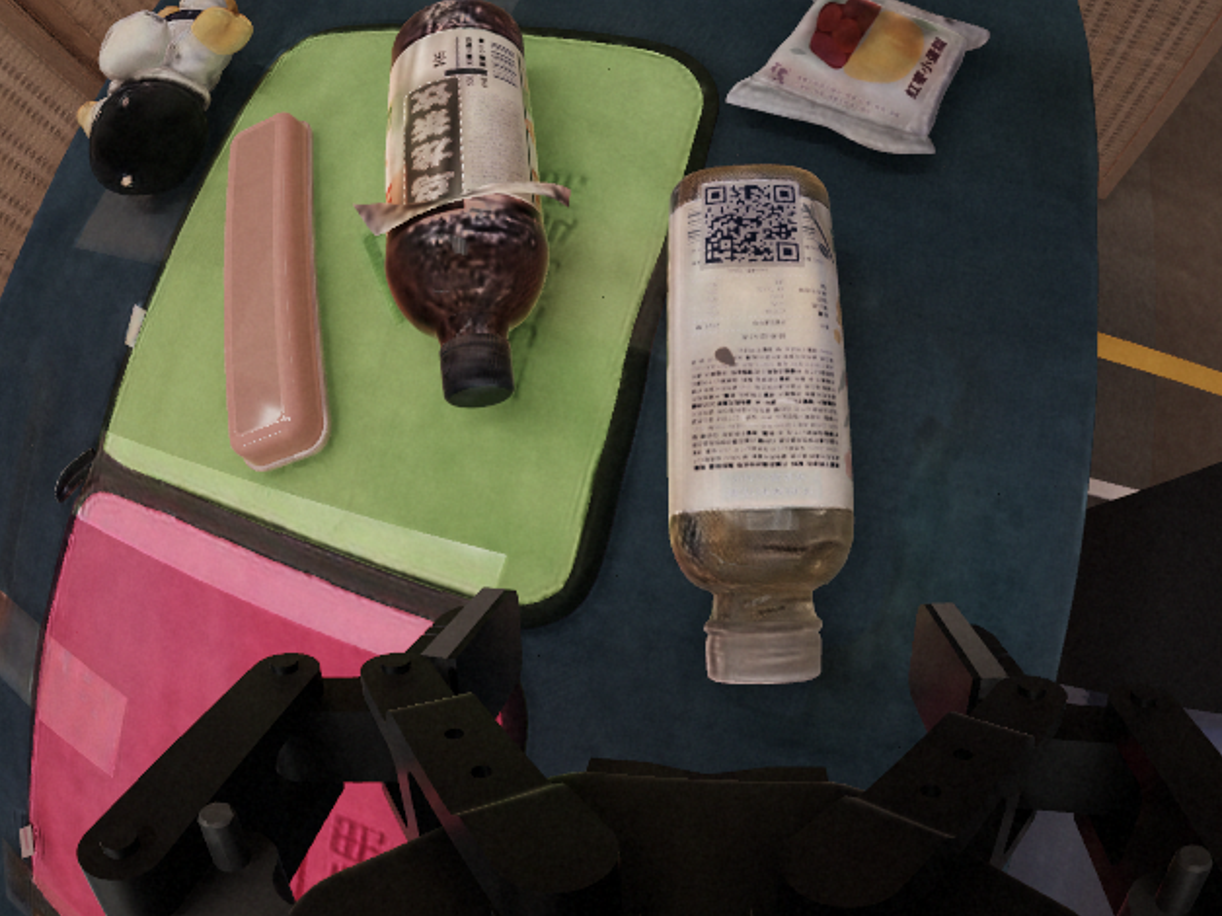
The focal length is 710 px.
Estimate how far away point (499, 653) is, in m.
0.132
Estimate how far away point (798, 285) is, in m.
0.230
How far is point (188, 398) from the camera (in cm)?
29.9
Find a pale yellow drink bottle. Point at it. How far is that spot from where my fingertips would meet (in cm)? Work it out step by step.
Where the fingertips would meet: pixel (716, 631), depth ~ 15.0 cm
Pale yellow drink bottle: pixel (757, 390), depth ~ 22.1 cm
Forward = object depth - fingertip depth = 22.1 - 15.0 = 7.1 cm
Right of the fingertips ~ 1.5 cm
Down from the fingertips ~ -5.5 cm
Total distance = sqrt(forward**2 + right**2 + down**2) = sqrt(7.1**2 + 1.5**2 + (-5.5)**2) = 9.1 cm
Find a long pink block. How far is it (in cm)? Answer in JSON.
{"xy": [267, 250], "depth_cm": 28.7}
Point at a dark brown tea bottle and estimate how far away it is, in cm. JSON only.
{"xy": [437, 252], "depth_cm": 23.7}
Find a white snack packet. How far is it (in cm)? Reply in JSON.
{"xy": [881, 73], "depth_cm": 29.1}
